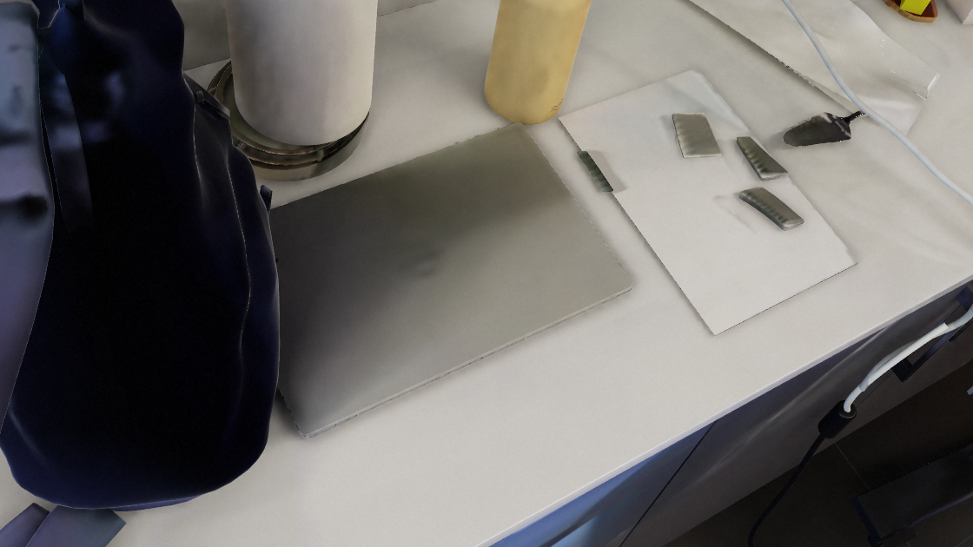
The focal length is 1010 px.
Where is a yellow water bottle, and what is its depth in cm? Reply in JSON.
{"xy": [552, 24], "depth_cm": 100.6}
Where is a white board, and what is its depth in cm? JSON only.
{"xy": [684, 173], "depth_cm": 112.5}
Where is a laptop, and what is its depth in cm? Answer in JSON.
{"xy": [469, 282], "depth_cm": 97.9}
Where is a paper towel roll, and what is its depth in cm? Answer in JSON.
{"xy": [324, 37], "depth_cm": 88.7}
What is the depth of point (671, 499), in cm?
129.6
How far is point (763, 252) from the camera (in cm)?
107.7
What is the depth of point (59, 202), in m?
0.70
